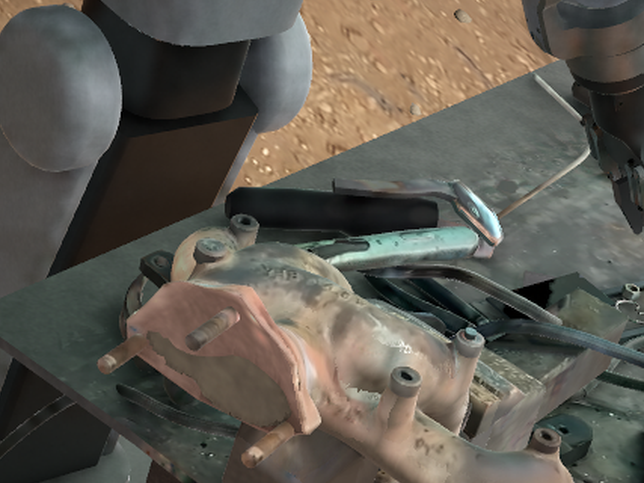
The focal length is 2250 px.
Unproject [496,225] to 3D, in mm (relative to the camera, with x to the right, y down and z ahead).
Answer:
(153, -14, 1970)

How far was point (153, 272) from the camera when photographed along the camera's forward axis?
1.441 metres

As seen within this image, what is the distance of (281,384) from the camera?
1239 mm

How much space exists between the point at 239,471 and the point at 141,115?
66.6 cm

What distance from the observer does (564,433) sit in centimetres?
176.4

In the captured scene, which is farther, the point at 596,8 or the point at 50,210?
the point at 50,210

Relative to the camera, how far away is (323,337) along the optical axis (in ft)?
4.185

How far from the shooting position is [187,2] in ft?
6.110

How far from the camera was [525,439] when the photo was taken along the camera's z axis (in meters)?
1.553

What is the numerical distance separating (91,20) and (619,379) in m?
0.545

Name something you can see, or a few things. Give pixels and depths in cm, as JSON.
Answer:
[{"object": "electrode holder", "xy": [362, 219], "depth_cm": 192.2}, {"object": "rusty exhaust manifold", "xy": [347, 361], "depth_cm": 127.8}]

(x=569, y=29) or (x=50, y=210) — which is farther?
(x=50, y=210)

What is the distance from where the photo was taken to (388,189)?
191.3 cm

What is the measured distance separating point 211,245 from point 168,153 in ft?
2.385

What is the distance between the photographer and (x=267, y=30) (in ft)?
6.351

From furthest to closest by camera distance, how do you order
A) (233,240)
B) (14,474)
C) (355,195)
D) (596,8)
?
(14,474) → (355,195) → (596,8) → (233,240)

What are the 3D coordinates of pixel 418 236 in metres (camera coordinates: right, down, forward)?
(0.064, -0.004, 1.502)

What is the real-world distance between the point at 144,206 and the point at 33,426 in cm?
33.6
